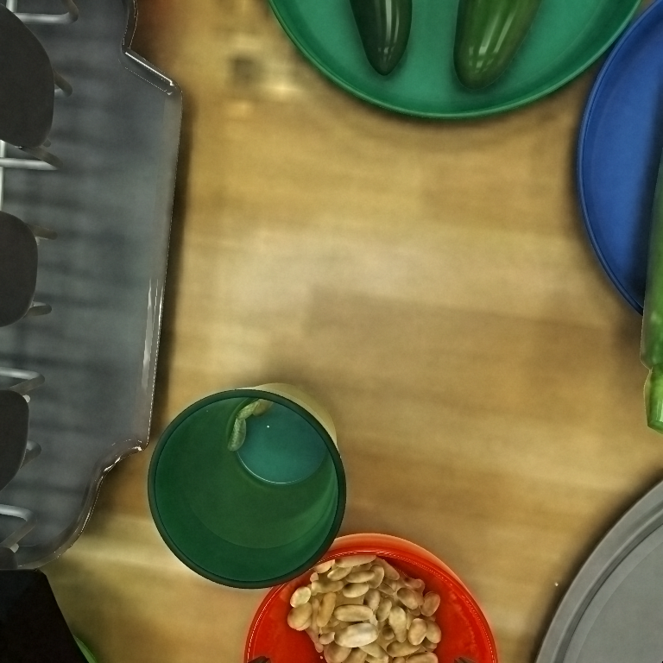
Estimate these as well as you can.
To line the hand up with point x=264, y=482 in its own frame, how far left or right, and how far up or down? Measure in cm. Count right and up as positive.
-4.6, -5.0
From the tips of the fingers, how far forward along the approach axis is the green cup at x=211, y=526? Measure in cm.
9.8
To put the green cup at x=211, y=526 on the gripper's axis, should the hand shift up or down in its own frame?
down
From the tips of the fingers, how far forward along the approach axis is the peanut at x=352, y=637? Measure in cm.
10.3
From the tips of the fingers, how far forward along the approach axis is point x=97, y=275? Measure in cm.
16.8
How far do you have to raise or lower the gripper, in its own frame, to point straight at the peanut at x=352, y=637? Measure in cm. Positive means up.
-10.3
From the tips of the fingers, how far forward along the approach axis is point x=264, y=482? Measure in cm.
15.0
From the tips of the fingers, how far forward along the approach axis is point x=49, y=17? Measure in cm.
16.7
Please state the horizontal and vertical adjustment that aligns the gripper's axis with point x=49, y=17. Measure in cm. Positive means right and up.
-12.9, 16.5
